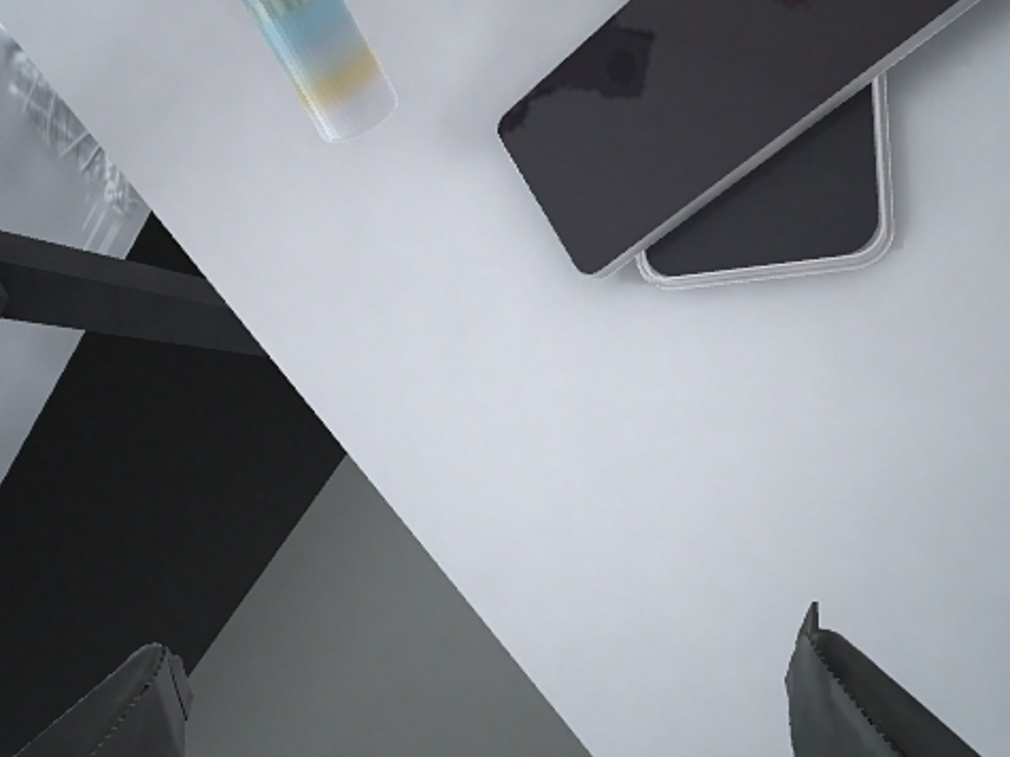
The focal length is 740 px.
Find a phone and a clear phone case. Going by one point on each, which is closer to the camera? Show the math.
Phone: pixel (736, 228), depth ≈ 23.5 cm
Clear phone case: pixel (885, 234), depth ≈ 21.3 cm
Comparison: 21.3 < 23.5
Answer: clear phone case
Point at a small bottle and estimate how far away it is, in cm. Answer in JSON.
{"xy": [347, 111], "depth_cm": 26.8}
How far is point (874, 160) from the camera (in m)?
0.22
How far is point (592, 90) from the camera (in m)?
0.26
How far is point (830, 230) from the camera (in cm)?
22.1
